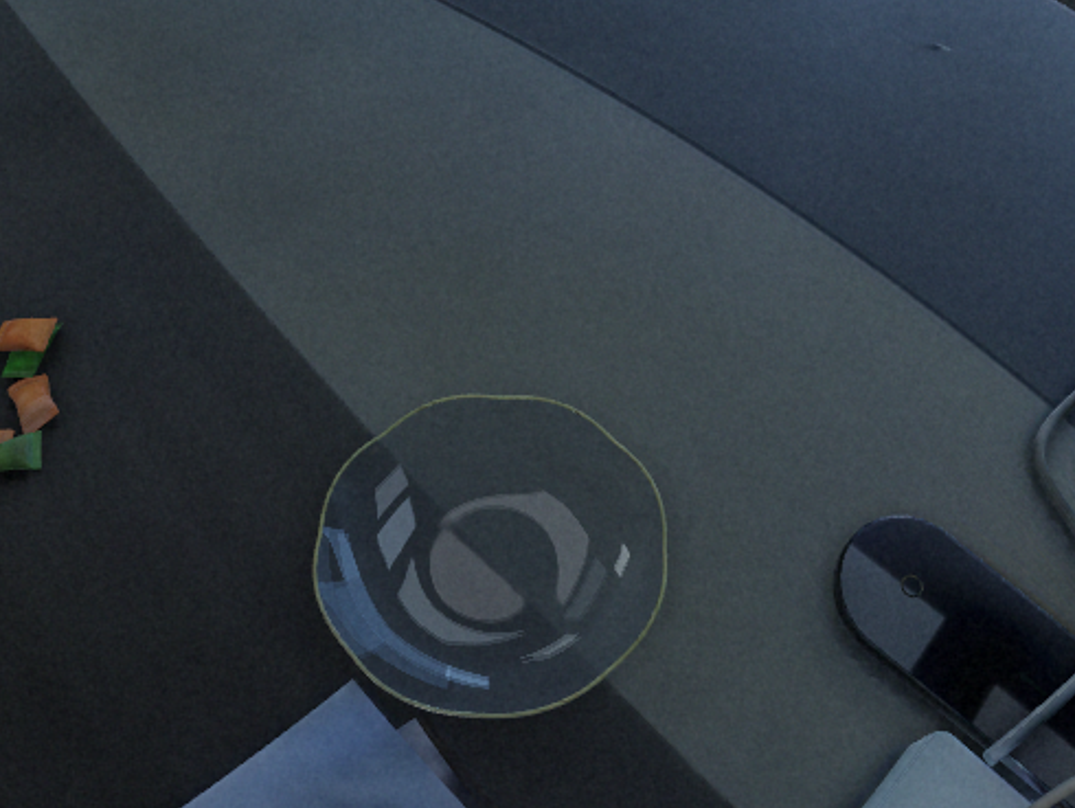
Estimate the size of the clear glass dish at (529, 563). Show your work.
Actual size ≈ 15.4 cm
Edges: (314, 556), (666, 556)
Size in the image = 666 - 314 = 352 px
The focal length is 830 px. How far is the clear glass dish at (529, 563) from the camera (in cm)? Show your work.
Depth = focal length · actual size / size in the image = 830 · 15.4 / 352 = 36.3 cm
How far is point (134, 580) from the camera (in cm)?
37.1
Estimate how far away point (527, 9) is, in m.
0.639
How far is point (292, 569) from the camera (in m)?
0.375
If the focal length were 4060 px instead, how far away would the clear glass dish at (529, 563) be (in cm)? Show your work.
Depth = focal length · actual size / size in the image = 4060 · 15.4 / 352 = 177.6 cm
